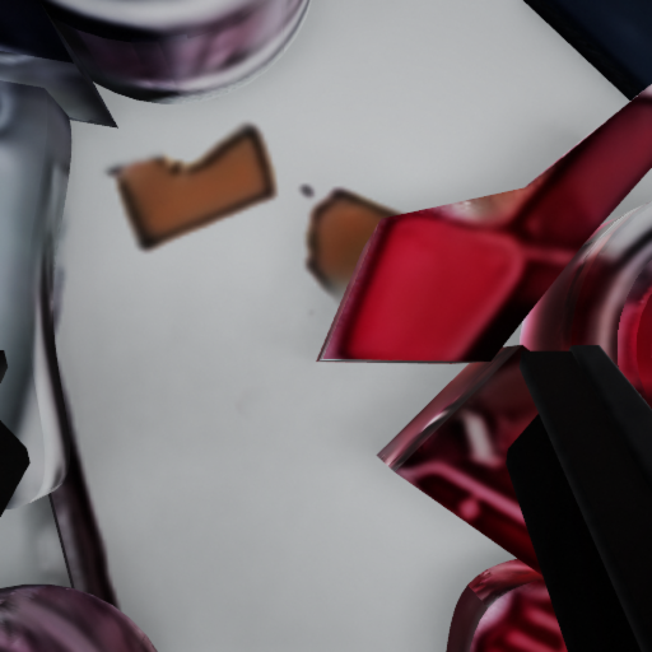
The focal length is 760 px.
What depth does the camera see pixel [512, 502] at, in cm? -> Approximately 21.7 centimetres.
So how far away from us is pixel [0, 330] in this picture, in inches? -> Approximately 9.0 inches.
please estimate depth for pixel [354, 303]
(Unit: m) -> Approximately 0.212 metres.
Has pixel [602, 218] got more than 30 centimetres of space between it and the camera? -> No.
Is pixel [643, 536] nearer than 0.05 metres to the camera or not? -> No.
